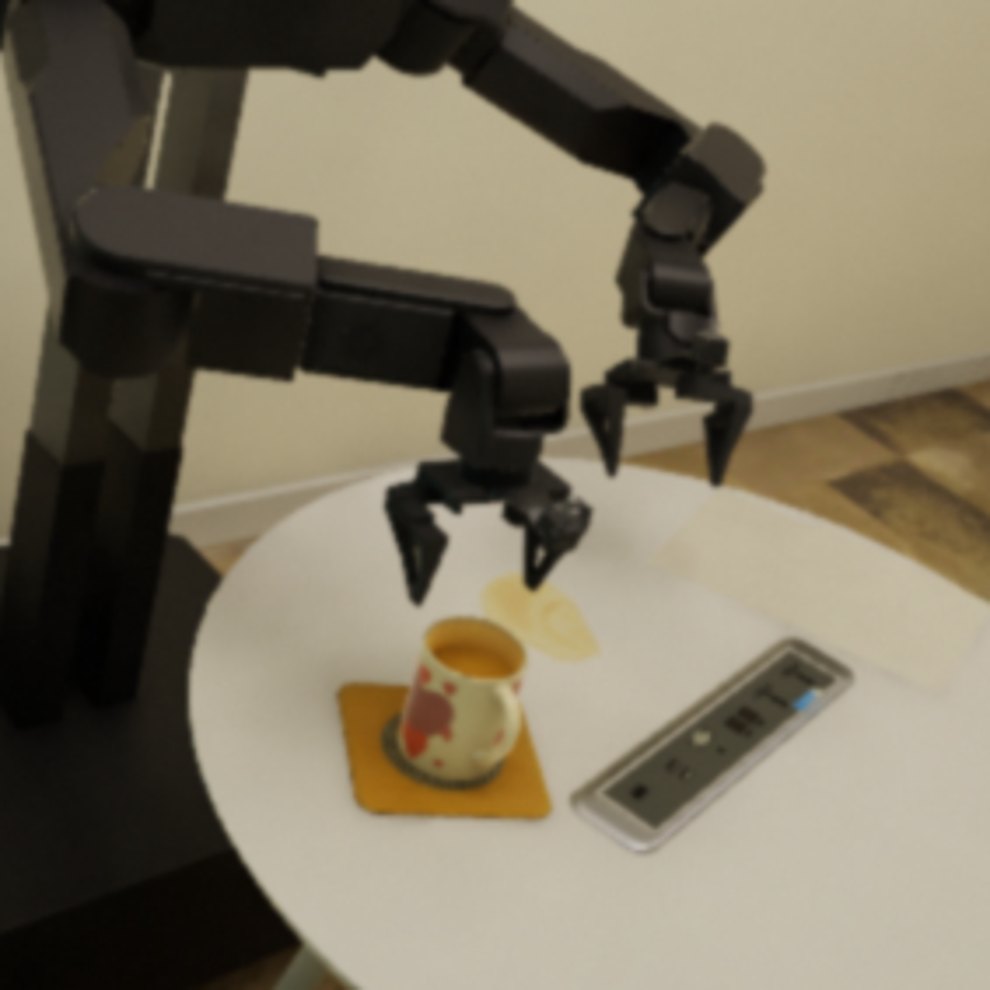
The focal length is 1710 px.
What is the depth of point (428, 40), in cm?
167.8
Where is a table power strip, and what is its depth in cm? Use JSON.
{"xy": [680, 764], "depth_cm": 140.6}
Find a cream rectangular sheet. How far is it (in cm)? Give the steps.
Location: (869, 606)
Edges: (685, 524), (956, 647)
Size in the image = √((956 − 685)² + (647 − 524)²) = 298 px
Real size ≈ 30.1 cm
Distance from the camera = focal length × real size ÷ size in the image = 1710 × 30.1 ÷ 298 = 172.7 cm
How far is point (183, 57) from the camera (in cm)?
149.3
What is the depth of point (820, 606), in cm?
169.8
